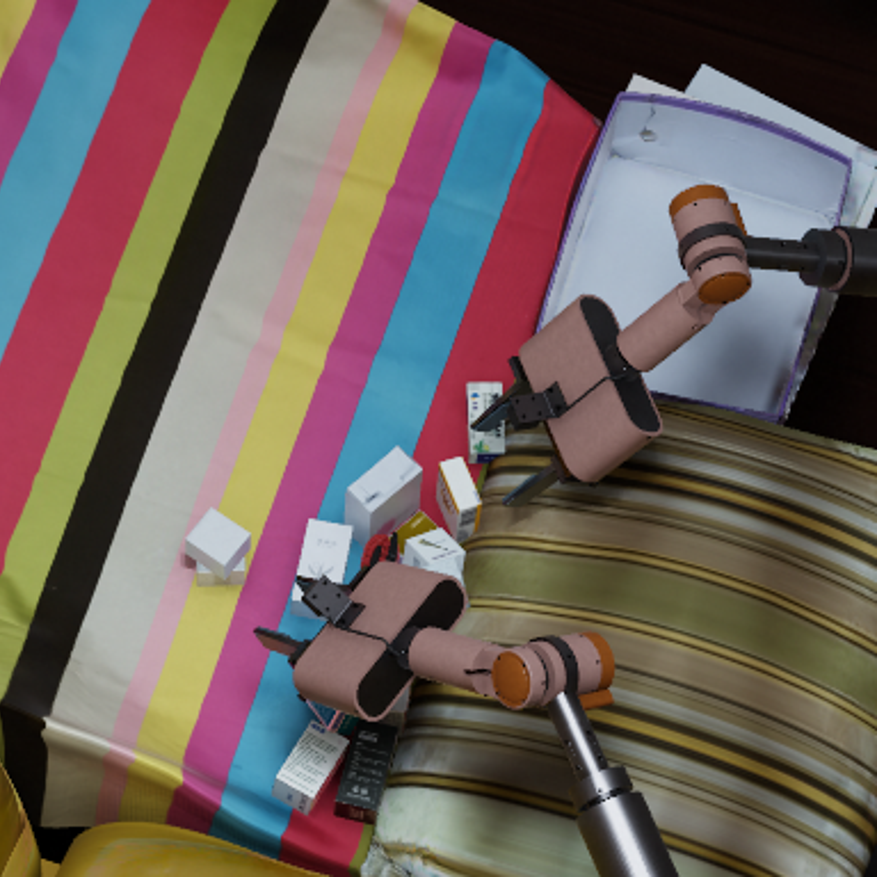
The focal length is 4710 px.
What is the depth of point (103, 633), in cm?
425.8
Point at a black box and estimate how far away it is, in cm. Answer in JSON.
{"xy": [377, 754], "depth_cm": 417.2}
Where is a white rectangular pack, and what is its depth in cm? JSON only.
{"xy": [464, 515], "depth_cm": 425.3}
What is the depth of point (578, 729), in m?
3.878
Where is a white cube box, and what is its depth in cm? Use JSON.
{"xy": [204, 546], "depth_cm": 422.7}
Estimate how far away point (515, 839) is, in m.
4.137
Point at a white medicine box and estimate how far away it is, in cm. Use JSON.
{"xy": [314, 750], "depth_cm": 416.8}
